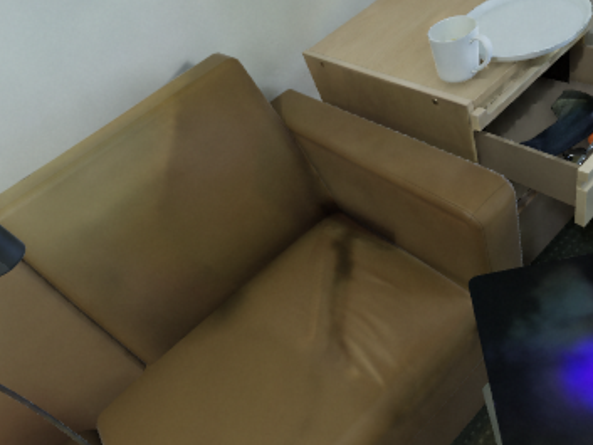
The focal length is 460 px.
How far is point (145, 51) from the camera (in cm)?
113.0
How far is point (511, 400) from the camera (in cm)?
49.1
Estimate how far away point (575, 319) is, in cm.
52.6
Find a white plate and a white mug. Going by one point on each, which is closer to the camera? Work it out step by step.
White plate: at (538, 12), depth ≈ 97.1 cm
White mug: at (457, 59), depth ≈ 85.3 cm
Depths: 85.3 < 97.1
Closer to the camera: white mug
